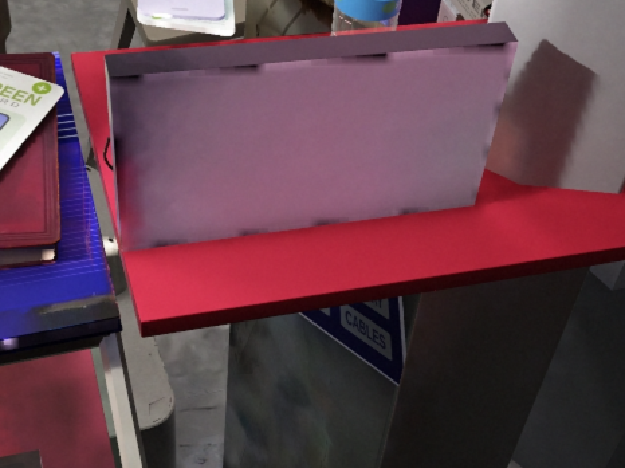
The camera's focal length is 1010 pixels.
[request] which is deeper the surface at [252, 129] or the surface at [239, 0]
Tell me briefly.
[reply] My answer is the surface at [239, 0].
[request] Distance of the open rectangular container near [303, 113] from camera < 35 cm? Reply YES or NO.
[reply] NO
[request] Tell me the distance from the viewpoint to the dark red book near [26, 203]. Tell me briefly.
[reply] Estimated at 70.5 cm.
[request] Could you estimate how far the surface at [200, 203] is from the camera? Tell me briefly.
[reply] That's 71.1 cm.
